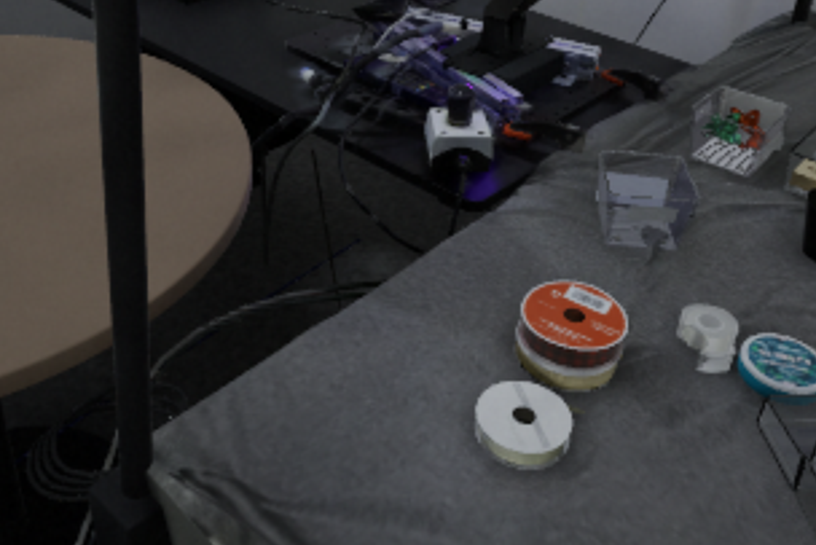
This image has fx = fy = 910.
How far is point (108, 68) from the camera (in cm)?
53.4
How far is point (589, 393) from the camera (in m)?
0.83
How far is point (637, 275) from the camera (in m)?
0.98
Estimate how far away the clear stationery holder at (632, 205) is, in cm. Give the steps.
Physical span ≈ 11.3 cm
Opposite edges: (596, 197), (697, 204)
Span in the image = √((697 − 596)² + (204 − 197)²) = 101 px
Depth = focal length × physical span ÷ span in the image = 910 × 11.3 ÷ 101 = 101.8 cm
